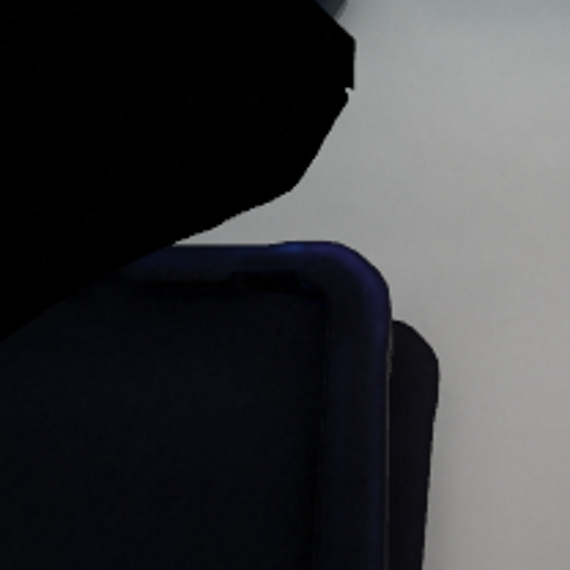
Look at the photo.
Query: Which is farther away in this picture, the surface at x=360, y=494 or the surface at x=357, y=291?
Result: The surface at x=357, y=291.
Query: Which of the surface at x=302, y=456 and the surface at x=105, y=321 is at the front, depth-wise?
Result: The surface at x=302, y=456.
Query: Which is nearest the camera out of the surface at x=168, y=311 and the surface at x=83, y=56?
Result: The surface at x=83, y=56.
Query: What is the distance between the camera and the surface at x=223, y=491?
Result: Around 13.1 cm.
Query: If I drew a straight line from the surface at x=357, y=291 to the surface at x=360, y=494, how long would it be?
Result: Around 4.7 cm.
